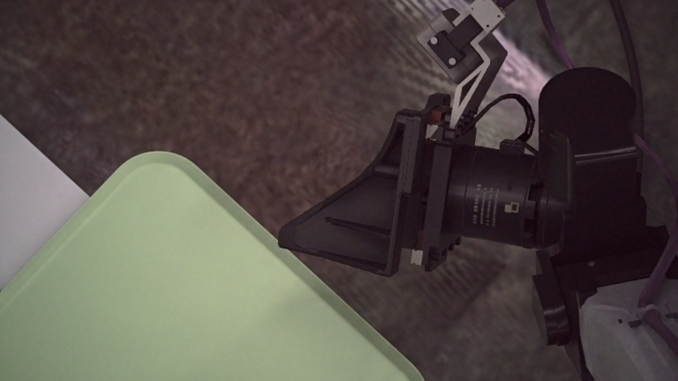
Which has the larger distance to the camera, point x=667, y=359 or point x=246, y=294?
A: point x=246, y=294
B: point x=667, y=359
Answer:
A
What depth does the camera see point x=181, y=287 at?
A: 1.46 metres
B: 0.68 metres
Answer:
A
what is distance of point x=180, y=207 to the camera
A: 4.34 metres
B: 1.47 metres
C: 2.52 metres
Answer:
B
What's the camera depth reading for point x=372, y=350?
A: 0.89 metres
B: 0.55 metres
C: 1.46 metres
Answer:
C
